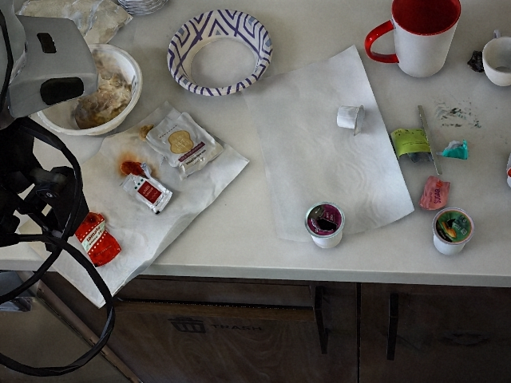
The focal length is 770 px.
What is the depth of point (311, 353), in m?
1.358
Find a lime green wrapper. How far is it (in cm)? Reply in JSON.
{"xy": [416, 152], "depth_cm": 99.8}
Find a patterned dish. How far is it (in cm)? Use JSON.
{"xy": [217, 48], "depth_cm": 115.2}
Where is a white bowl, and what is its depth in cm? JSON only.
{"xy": [107, 53], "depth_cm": 111.3}
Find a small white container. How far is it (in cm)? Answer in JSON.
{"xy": [456, 235], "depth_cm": 92.2}
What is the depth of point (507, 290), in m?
1.010
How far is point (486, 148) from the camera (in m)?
1.022
